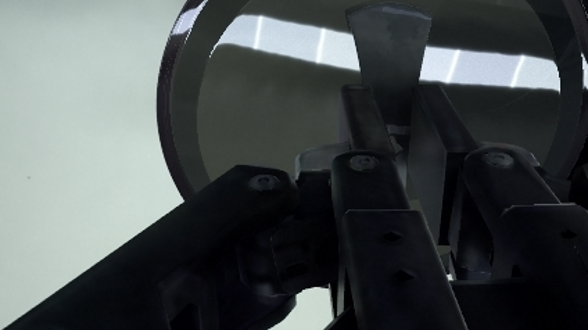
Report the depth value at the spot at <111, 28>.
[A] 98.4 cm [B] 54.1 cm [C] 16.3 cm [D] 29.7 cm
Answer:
D
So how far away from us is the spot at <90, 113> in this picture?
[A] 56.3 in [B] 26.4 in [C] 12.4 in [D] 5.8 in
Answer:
C
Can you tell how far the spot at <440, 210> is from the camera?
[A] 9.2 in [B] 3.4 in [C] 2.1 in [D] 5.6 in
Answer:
D
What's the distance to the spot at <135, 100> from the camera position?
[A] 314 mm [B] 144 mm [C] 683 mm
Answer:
A
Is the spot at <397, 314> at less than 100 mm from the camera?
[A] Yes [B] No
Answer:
A
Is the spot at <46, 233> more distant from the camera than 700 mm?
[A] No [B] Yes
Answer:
A
